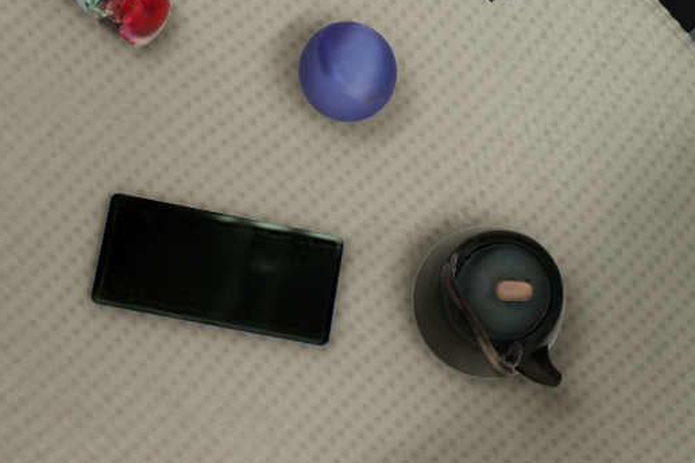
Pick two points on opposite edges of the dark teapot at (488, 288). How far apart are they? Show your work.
True size ~ 10.4 cm
Edge pixels: (485, 379), (491, 225)
Size in the image = sqrt((491 - 485)**2 + (379 - 225)**2) = 154 px
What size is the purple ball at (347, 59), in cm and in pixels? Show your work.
True size ~ 6.4 cm
Edge pixels: (347, 21), (347, 122)
Size in the image = 122 - 21 = 101 px
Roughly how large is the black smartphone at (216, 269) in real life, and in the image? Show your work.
True size ~ 15.5 cm
Edge pixels: (100, 247), (335, 292)
Size in the image = sqrt((335 - 100)**2 + (292 - 247)**2) = 239 px
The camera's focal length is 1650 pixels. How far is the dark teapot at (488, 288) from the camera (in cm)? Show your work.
Depth = focal length * true size / size in the image = 1650 * 10.4 / 154 = 111.4 cm
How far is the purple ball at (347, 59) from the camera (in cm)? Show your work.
Depth = focal length * true size / size in the image = 1650 * 6.4 / 101 = 104.6 cm
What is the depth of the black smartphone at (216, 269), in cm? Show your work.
Depth = focal length * true size / size in the image = 1650 * 15.5 / 239 = 107.0 cm
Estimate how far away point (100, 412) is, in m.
1.07
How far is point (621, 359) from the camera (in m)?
1.14
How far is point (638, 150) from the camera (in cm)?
114.5
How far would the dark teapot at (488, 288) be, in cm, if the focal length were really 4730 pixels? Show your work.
Depth = focal length * true size / size in the image = 4730 * 10.4 / 154 = 319.4 cm
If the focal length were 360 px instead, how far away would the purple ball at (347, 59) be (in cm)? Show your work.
Depth = focal length * true size / size in the image = 360 * 6.4 / 101 = 22.8 cm
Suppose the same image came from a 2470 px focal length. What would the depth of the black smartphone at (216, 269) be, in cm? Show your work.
Depth = focal length * true size / size in the image = 2470 * 15.5 / 239 = 160.2 cm
